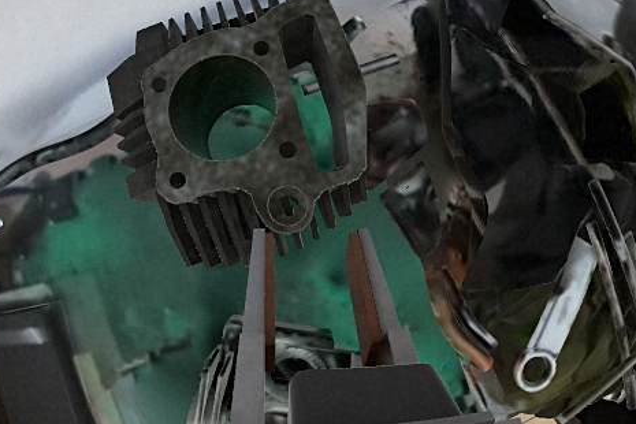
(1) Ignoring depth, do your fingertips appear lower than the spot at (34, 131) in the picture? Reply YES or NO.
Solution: YES.
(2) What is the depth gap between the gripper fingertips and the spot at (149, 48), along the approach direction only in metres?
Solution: About 0.11 m.
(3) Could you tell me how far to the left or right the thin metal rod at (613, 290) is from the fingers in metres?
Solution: Right by 0.23 m.
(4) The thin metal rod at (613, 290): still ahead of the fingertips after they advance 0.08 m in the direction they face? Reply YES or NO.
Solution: NO.
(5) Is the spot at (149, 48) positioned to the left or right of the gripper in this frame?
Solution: Left.
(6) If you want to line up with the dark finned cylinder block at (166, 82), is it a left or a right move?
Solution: Left.
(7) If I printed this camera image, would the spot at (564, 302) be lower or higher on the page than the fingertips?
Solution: Lower.
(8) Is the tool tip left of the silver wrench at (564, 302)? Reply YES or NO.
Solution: YES.
